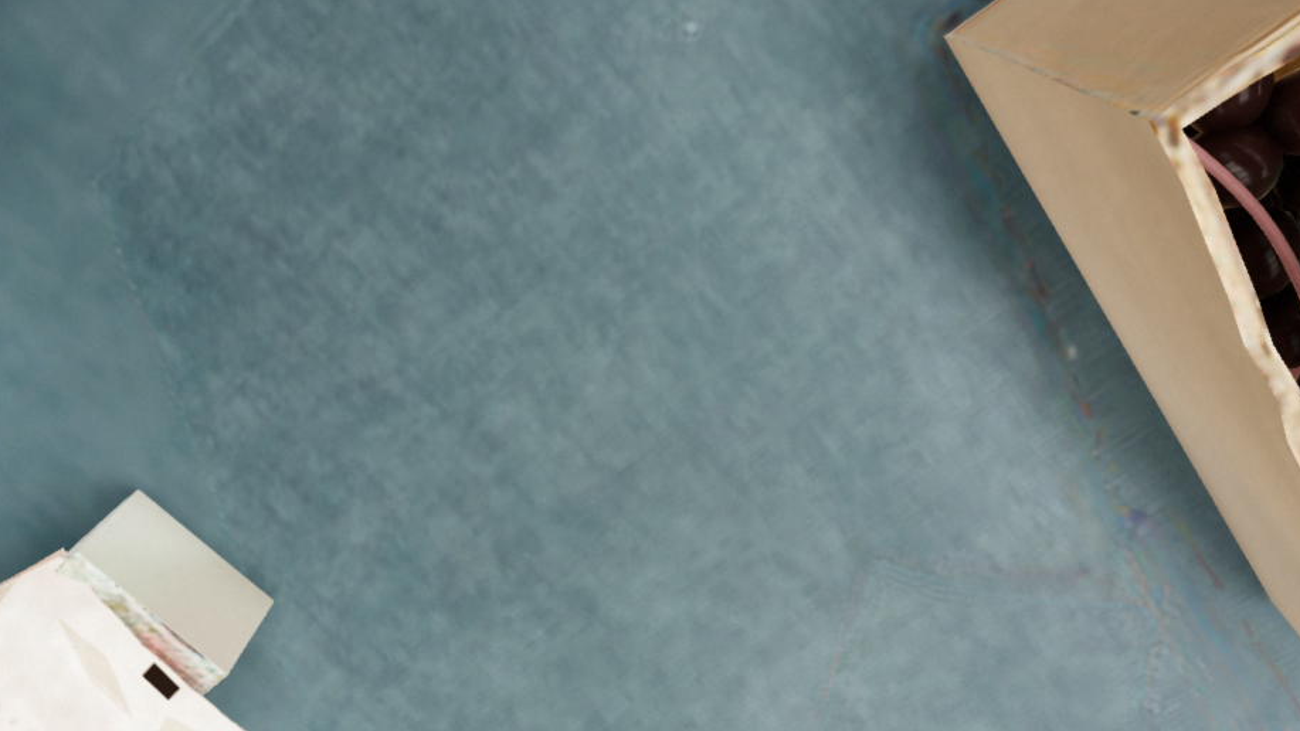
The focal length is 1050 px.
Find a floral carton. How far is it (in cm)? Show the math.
Location: (200, 636)
Edges: (93, 528), (242, 652)
Size in the image = sqrt((242 - 93)**2 + (652 - 528)**2) = 194 px
True size ~ 5.9 cm
Distance from the camera = focal length * true size / size in the image = 1050 * 5.9 / 194 = 31.9 cm
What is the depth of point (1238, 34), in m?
0.149
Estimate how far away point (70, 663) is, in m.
0.319
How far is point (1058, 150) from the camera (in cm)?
22.3
